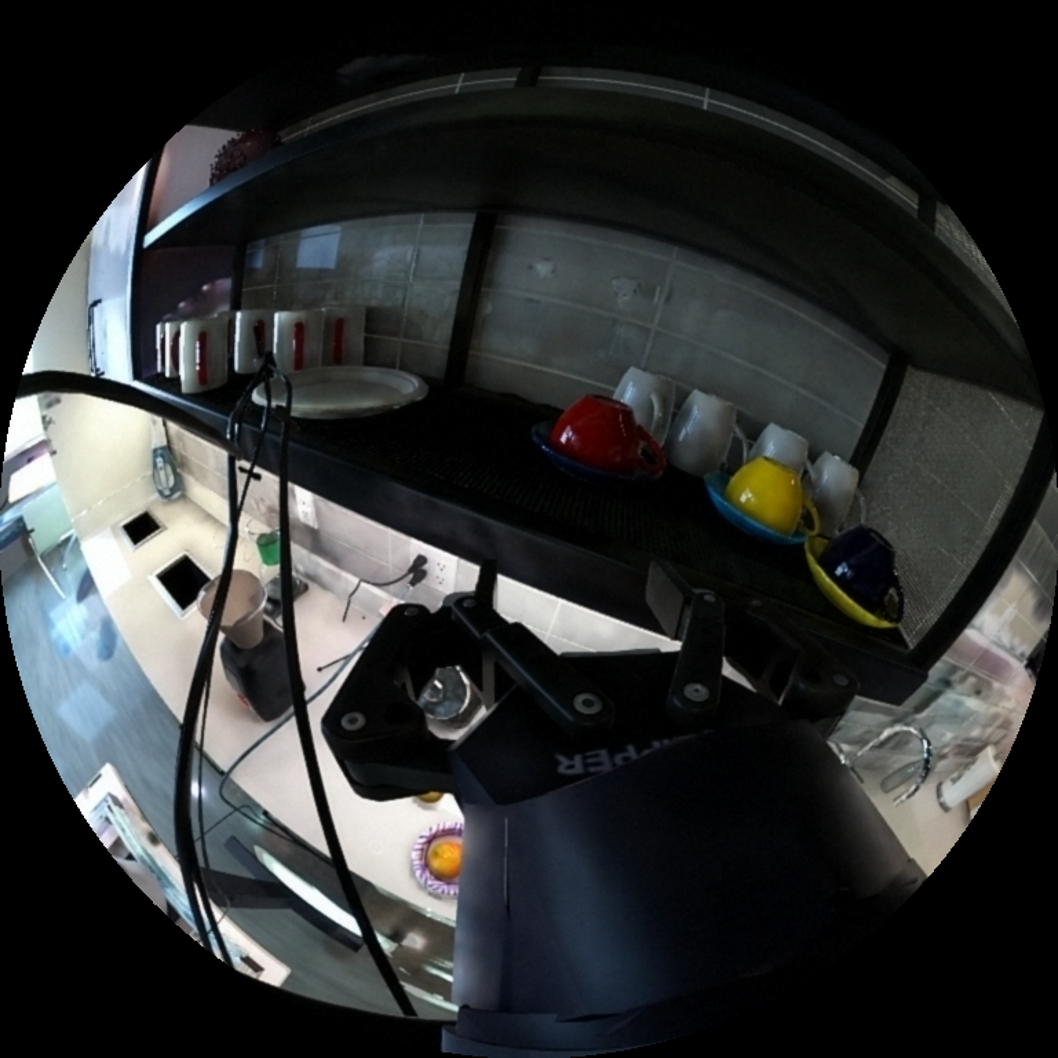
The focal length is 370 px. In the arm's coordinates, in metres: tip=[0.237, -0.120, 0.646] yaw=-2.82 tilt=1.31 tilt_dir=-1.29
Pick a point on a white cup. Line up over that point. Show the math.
White cup: pixel (701, 429)
Spot straight below the gripper: (467, 827)
Gap right in the image ~ 0.194 m
Gap up in the image ~ 0.261 m
Image right, in the arm's axes = (cos(yaw), sin(yaw)) = (cos(-2.82), sin(-2.82)) = (-0.949, -0.316)
Image up, in the arm's axes = (-sin(yaw), cos(yaw)) = (0.316, -0.949)
Move = gap right * image right + gap up * image up = 0.194 * (-0.949, -0.316) + 0.261 * (0.316, -0.949) = (-0.102, -0.309) m
New position = tip + move = (0.237, -0.120) + (-0.102, -0.309) = (0.135, -0.429) m
Distance to move = sqrt((-0.102)**2 + (-0.309)**2) = 0.325 m
Already lined up (within 0.02 m)? 0.325 >= 0.02, so no
